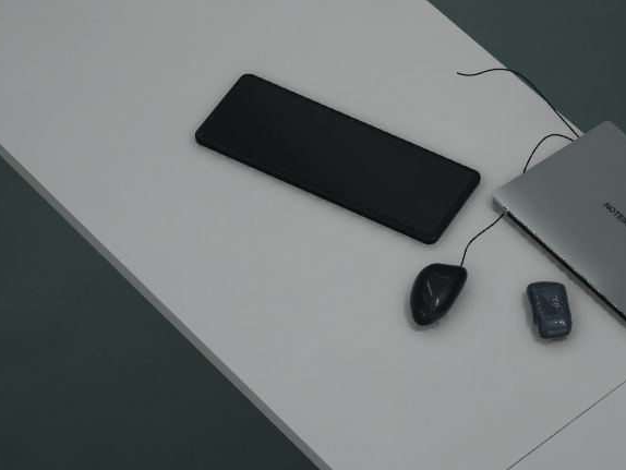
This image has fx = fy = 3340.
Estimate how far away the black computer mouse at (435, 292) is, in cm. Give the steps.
Real size ≈ 5.9 cm
Edge pixels: (414, 280), (454, 303)
Size in pixels = sqrt((454 - 414)^2 + (303 - 280)^2) = 46 px
Depth = focal length * real size / size in pixels = 3340 * 5.9 / 46 = 428.4 cm
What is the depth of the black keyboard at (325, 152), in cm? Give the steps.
Real size ≈ 36.0 cm
Edge pixels: (217, 105), (460, 211)
Size in pixels = sqrt((460 - 217)^2 + (211 - 105)^2) = 265 px
Depth = focal length * real size / size in pixels = 3340 * 36.0 / 265 = 453.7 cm
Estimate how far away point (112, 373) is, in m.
5.163
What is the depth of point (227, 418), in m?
5.107
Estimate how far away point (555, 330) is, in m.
4.125
